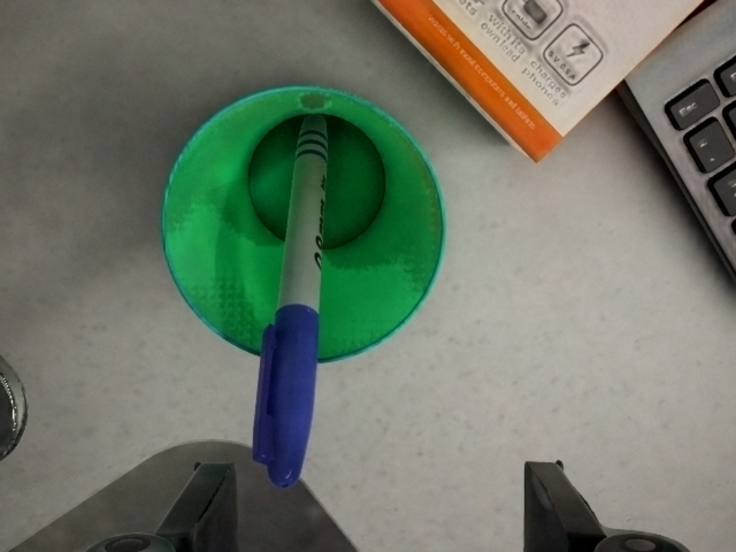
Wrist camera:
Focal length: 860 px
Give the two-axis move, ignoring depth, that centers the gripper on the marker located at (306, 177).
Left 2.2cm / up 6.6cm
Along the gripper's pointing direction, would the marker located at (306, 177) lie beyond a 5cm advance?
Yes
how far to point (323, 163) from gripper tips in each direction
Left 1.6cm / up 7.0cm / forward 12.3cm
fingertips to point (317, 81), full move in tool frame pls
Left 2.0cm / up 10.0cm / forward 14.6cm
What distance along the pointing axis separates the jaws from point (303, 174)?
11.6cm
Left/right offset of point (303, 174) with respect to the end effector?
Left 2.3cm
